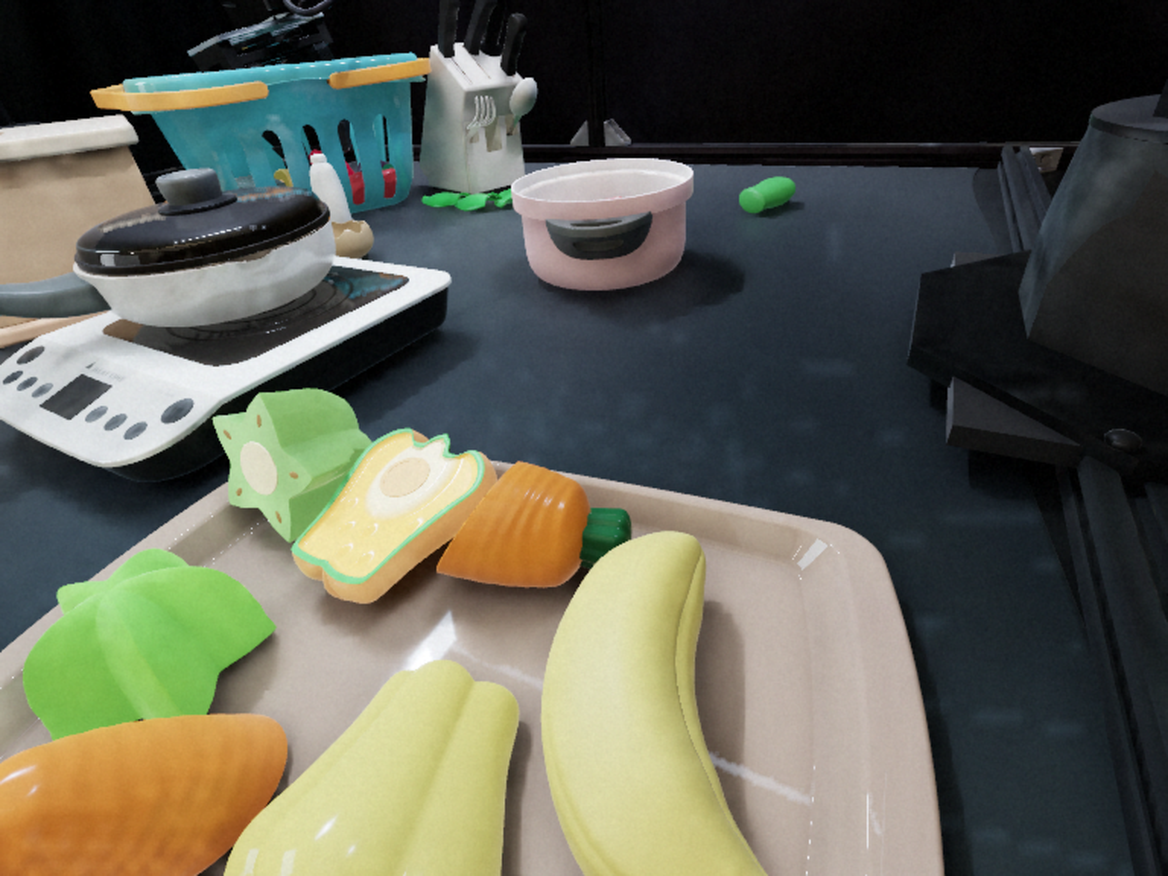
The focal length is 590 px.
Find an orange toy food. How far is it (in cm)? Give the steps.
Pixel: (537, 520)
Edges: (514, 585), (576, 480)
Span in the image = sqrt((576 - 514)^2 + (585 - 480)^2) = 122 px
Real span: about 3.3 cm
Depth = focal length * real span / span in the image = 590 * 3.3 / 122 = 16.0 cm
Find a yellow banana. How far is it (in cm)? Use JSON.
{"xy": [644, 806], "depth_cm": 9.4}
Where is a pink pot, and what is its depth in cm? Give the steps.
Pixel: (554, 234)
Edges: (523, 230), (685, 219)
Span in the image = sqrt((685 - 523)^2 + (230 - 219)^2) = 162 px
Real span: about 10.1 cm
Depth = focal length * real span / span in the image = 590 * 10.1 / 162 = 36.8 cm
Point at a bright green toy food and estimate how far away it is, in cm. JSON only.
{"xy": [152, 662], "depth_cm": 13.1}
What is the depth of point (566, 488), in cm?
15.9
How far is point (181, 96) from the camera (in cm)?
44.8
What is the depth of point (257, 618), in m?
0.160
